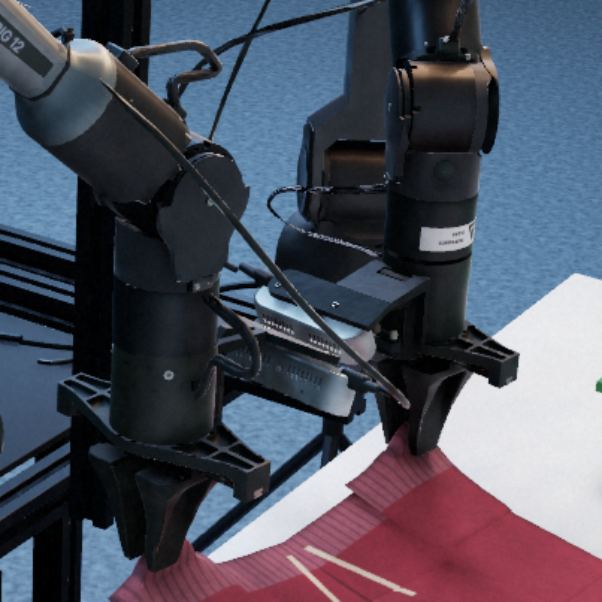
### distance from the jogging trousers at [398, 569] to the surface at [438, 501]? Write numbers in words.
Seventy-six millimetres

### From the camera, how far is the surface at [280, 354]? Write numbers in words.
One thousand ninety millimetres

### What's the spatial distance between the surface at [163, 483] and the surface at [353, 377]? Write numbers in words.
One hundred twenty-one millimetres

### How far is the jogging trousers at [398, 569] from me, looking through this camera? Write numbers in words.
One thousand one hundred ninety-five millimetres

